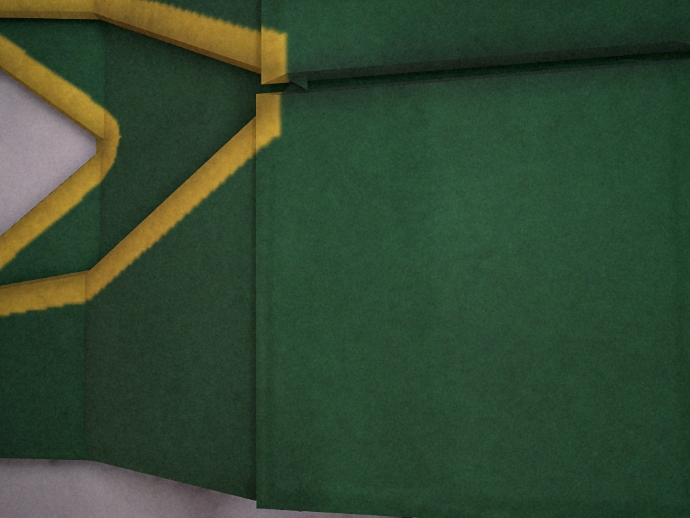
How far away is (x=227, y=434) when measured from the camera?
0.166m

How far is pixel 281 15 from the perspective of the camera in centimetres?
15.8

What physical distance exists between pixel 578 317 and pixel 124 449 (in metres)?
0.111

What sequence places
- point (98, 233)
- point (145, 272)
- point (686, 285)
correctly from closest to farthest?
point (686, 285) < point (145, 272) < point (98, 233)

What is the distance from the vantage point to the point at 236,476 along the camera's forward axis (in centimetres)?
16.5

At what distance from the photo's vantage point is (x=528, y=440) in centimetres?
14.2

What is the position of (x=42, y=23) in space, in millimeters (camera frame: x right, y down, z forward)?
(-81, -63, 219)

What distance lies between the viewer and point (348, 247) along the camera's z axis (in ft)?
0.501

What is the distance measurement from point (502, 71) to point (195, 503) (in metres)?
0.129

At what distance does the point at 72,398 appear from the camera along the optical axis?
0.673 ft

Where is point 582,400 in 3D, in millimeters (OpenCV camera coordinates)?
(41, 24, 140)

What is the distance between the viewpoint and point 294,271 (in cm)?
15.5

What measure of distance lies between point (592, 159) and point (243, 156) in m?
0.069

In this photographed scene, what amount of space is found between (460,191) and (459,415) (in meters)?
0.040

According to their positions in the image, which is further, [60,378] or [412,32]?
[60,378]

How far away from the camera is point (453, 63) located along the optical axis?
0.493ft

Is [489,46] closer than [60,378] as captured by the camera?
Yes

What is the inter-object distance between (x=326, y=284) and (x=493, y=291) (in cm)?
3.1

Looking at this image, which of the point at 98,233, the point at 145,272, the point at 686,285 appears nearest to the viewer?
the point at 686,285

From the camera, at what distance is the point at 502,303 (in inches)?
5.69

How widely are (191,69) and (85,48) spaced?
0.045 m

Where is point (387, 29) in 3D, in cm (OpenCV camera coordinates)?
(0.8, -4.3, 15.3)
